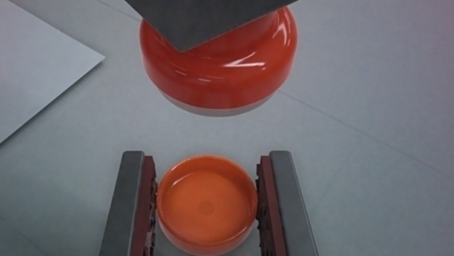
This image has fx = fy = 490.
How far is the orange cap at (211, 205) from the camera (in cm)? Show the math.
Physical size ≈ 2.5 cm
Edges: (156, 205), (257, 205)
Size in pixels = 257 − 156 = 101 px
Distance from the camera = focal length × physical size ÷ size in pixels = 490 × 2.5 ÷ 101 = 12.1 cm
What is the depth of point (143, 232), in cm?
10.3
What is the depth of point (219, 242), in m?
0.116
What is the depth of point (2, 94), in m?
0.172
